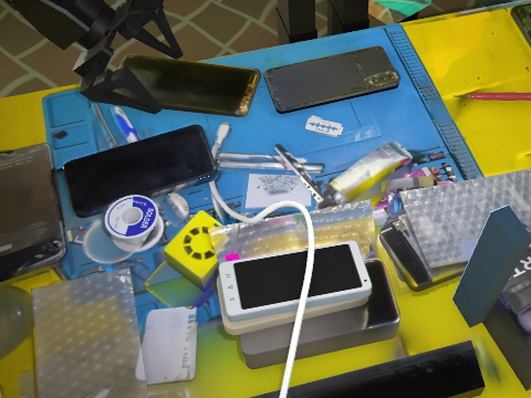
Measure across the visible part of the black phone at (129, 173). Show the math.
Actual size ≈ 15.9 cm
Edge pixels: (68, 192), (211, 150)
Size in the image = √((211 − 68)² + (192 − 150)²) = 149 px
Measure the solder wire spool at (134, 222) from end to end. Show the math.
Actual size ≈ 6.1 cm
Edge pixels: (122, 198), (147, 248)
Size in the image = √((147 − 122)² + (248 − 198)²) = 56 px
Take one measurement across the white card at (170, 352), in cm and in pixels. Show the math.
Actual size ≈ 7.7 cm
Edge pixels: (170, 308), (170, 383)
Size in the image = 383 − 308 = 75 px
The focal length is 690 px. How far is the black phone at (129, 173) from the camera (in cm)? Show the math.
Distance from the camera = focal length × actual size ÷ size in the image = 690 × 15.9 ÷ 149 = 73.6 cm
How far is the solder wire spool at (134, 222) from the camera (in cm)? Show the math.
Distance from the camera = focal length × actual size ÷ size in the image = 690 × 6.1 ÷ 56 = 75.2 cm
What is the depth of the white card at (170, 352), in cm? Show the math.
Distance from the camera = focal length × actual size ÷ size in the image = 690 × 7.7 ÷ 75 = 70.8 cm
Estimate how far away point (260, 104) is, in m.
0.86
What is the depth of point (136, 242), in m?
0.73
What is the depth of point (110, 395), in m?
0.62
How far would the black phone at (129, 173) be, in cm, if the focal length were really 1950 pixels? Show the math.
Distance from the camera = focal length × actual size ÷ size in the image = 1950 × 15.9 ÷ 149 = 208.1 cm
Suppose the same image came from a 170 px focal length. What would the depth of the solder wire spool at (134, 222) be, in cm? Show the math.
Distance from the camera = focal length × actual size ÷ size in the image = 170 × 6.1 ÷ 56 = 18.5 cm
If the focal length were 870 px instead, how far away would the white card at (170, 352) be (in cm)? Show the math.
Distance from the camera = focal length × actual size ÷ size in the image = 870 × 7.7 ÷ 75 = 89.3 cm
